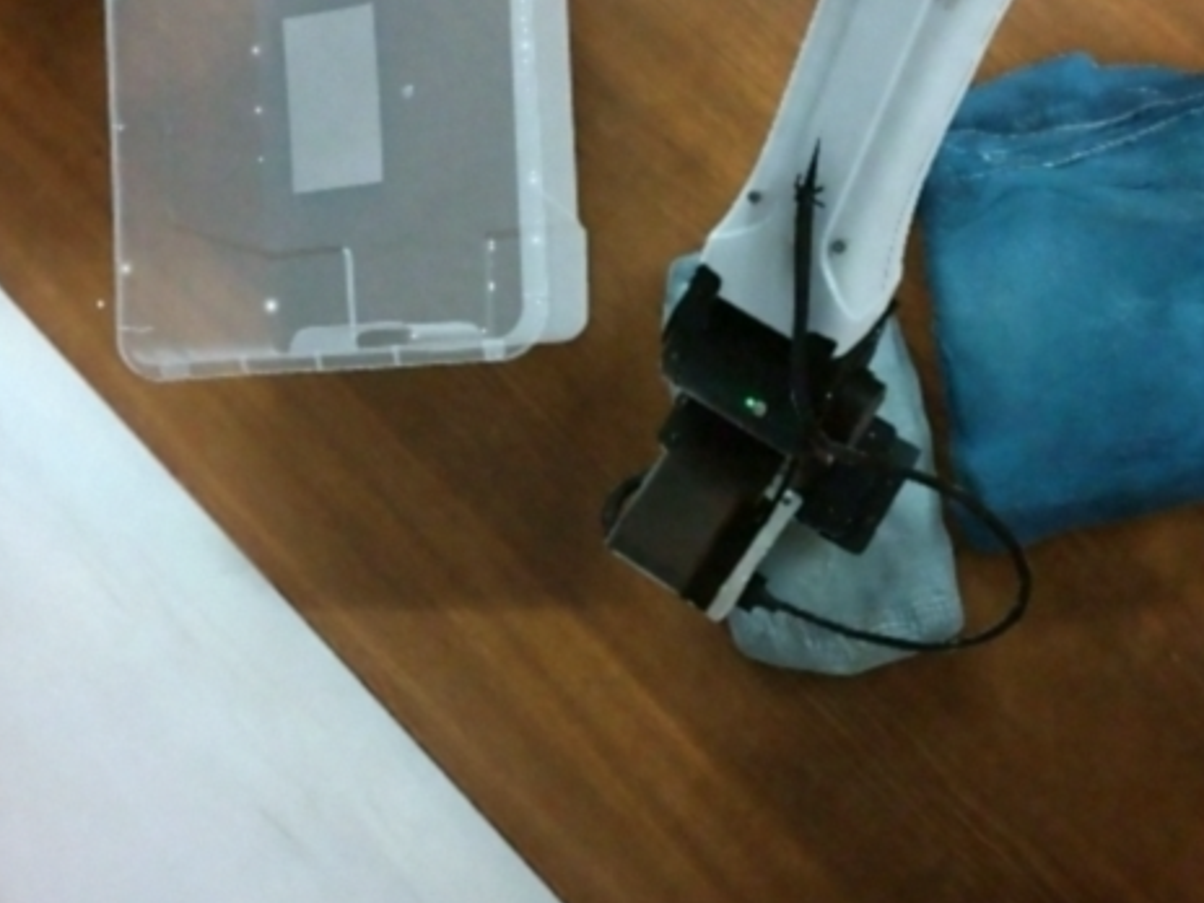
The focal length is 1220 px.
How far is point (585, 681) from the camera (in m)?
0.802
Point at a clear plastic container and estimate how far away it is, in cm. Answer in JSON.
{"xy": [315, 102], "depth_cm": 84.4}
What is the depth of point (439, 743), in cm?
83.2
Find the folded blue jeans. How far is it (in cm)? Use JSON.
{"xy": [1174, 385], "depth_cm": 64.3}
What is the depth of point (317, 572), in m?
0.858
